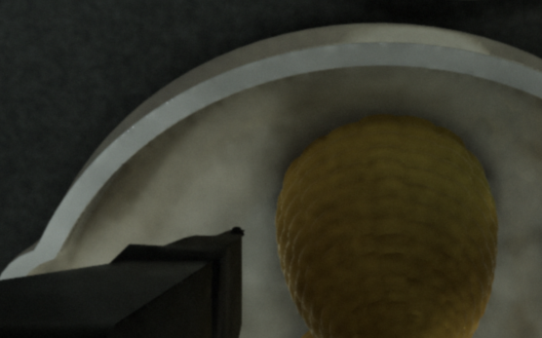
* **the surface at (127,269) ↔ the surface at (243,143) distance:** 5.0 cm
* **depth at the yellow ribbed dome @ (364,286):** 12.5 cm
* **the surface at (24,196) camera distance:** 16.4 cm
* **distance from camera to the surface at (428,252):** 12.6 cm
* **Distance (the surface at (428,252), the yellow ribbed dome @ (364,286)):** 1.0 cm
